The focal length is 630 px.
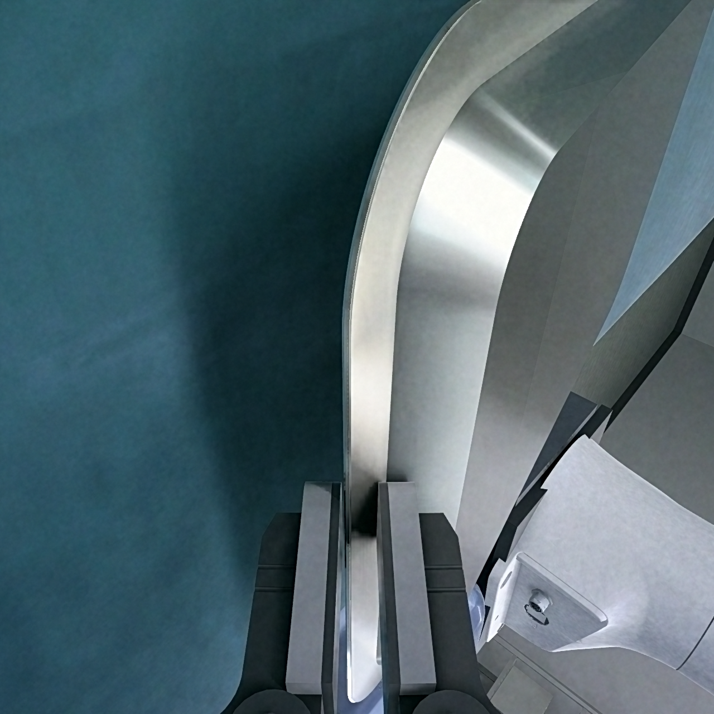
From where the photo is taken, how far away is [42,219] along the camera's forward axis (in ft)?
0.313

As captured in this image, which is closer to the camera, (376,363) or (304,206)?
(376,363)

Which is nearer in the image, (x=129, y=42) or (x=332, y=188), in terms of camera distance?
(x=129, y=42)

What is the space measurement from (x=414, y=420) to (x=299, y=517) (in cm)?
2.7

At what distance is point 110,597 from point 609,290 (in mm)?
220

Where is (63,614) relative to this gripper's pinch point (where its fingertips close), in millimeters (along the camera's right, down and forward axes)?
(-65, 22, 20)

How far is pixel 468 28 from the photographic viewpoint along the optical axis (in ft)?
0.277

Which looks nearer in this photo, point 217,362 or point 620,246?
point 217,362

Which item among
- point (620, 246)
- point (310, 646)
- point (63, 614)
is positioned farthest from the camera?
point (620, 246)

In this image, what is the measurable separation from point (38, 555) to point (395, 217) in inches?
3.87

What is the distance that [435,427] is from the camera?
111mm

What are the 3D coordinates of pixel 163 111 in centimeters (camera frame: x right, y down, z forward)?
(-3.1, -4.0, 10.3)

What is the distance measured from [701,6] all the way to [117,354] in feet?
0.669

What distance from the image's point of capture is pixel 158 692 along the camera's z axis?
185mm

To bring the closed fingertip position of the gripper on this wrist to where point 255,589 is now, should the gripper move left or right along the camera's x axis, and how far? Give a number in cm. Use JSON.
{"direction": "left", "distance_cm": 1.7}

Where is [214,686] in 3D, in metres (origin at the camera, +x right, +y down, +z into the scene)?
(-0.048, 0.111, 0.213)

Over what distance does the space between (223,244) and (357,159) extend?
0.134ft

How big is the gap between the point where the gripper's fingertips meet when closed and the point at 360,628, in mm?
40

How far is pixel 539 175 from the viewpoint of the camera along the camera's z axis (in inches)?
3.59

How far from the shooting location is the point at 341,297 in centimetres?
16.6

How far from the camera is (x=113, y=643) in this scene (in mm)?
157

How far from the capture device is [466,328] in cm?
9.7

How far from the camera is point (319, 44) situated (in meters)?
0.122

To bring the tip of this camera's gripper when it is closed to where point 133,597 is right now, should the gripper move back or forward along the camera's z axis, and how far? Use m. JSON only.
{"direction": "forward", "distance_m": 0.037}

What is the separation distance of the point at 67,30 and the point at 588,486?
483mm

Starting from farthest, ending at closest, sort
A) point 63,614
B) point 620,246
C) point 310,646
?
1. point 620,246
2. point 63,614
3. point 310,646

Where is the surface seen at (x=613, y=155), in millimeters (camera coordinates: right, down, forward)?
(58, -46, 144)
